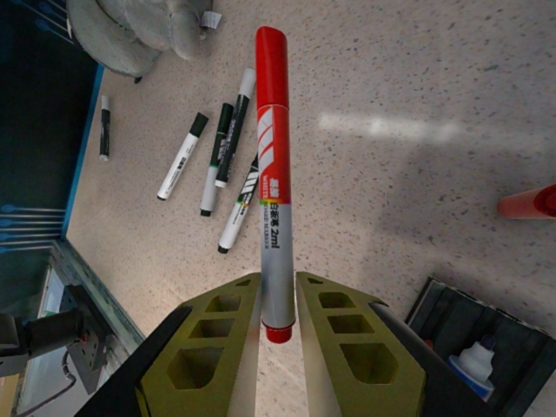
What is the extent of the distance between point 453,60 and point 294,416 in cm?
33.7

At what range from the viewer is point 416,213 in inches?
5.79

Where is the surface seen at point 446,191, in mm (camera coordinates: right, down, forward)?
(126, -13, 139)

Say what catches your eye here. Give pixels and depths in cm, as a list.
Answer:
- black pen [225, 164]: 22.7 cm

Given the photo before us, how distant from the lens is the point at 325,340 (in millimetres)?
46

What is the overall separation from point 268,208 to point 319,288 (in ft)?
0.125

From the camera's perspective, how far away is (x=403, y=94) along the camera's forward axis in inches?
6.18

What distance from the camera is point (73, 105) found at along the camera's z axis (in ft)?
1.590

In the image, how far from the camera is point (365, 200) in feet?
0.541

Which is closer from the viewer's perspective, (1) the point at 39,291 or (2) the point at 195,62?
(2) the point at 195,62

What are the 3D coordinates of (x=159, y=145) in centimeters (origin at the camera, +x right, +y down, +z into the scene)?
(-20.4, -10.8, 32.1)

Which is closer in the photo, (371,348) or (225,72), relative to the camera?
(371,348)

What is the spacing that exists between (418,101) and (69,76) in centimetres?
74.6

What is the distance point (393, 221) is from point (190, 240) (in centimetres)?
25.0

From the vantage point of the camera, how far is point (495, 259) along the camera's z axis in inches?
4.93

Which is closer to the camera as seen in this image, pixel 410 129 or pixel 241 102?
pixel 410 129

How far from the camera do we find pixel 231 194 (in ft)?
0.779

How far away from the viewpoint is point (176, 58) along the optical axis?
316 millimetres
